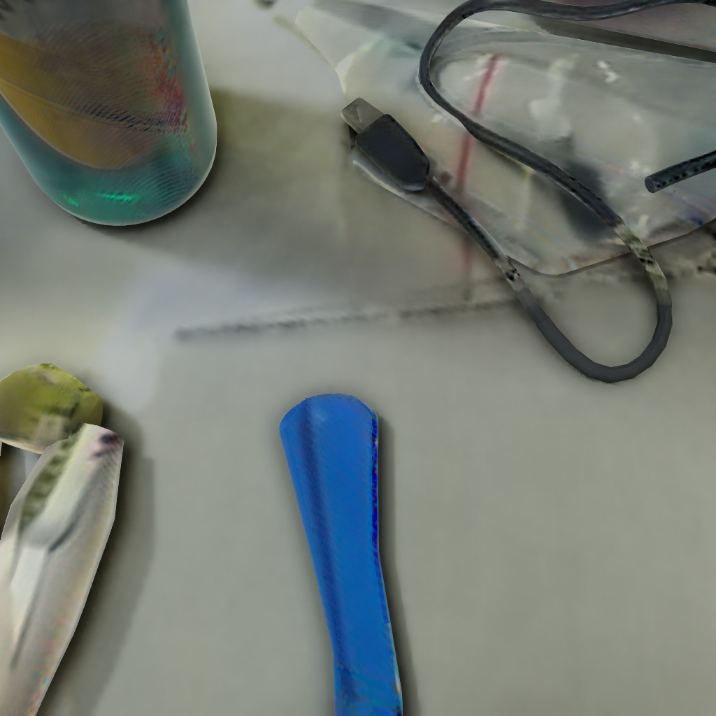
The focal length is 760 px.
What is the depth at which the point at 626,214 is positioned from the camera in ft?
0.51

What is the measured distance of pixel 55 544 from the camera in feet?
0.39

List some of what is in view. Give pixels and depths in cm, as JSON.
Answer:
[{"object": "black usb cable", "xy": [605, 212], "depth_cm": 14.6}]

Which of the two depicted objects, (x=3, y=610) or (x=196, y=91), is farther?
(x=196, y=91)

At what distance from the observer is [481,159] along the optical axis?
0.529 ft

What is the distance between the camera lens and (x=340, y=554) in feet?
0.42

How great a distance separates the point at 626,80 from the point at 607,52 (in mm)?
10

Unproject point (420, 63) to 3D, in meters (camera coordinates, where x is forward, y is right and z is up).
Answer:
(0.169, 0.014, 0.065)

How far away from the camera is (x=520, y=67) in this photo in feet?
0.56

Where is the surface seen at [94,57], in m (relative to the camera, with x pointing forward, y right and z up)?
(0.116, -0.040, 0.046)

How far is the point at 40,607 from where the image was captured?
0.12 metres

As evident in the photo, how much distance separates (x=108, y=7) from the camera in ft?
0.36

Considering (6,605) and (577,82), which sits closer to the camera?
(6,605)

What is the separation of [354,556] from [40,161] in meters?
0.09

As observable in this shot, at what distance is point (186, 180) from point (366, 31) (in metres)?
0.06

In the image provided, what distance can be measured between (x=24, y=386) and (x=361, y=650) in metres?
0.07

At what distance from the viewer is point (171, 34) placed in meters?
0.13

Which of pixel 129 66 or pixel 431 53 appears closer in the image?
pixel 129 66
